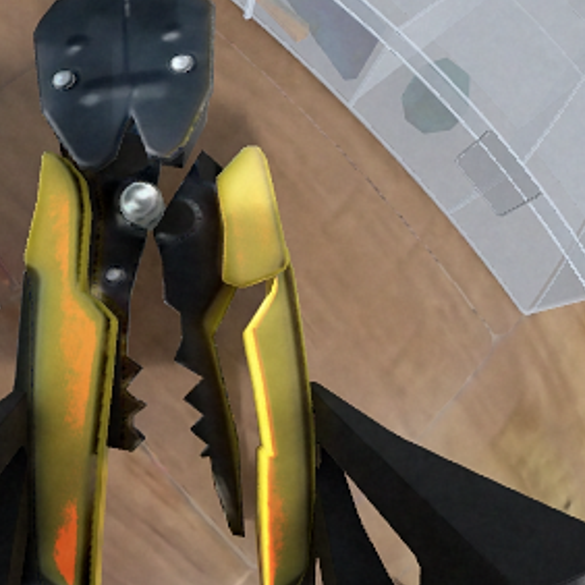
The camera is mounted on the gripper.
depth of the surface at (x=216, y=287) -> 0.109 m
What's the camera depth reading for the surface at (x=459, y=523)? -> 0.058 m
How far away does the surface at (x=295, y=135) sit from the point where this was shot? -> 0.192 m
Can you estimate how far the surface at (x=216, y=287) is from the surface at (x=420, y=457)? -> 0.057 m
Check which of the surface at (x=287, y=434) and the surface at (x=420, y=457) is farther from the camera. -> the surface at (x=287, y=434)
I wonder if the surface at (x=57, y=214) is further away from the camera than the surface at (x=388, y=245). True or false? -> false
